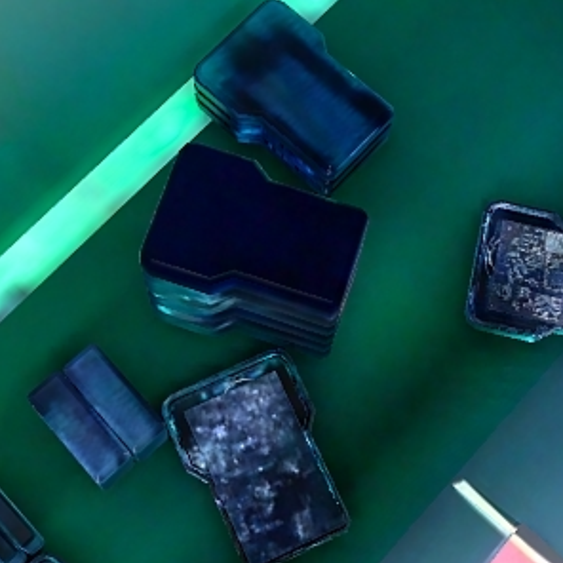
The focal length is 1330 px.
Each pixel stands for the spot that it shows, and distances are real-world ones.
Going straight from pixel (388, 316) to pixel (326, 0) covers 28.6 cm.
Pixel (288, 50) appears at a camera distance of 105.8 cm.
The vector from pixel (122, 59) to pixel (92, 381) has a length of 29.1 cm.
The direct distance between pixel (52, 238) and pixel (299, 145) works out to 21.3 cm.
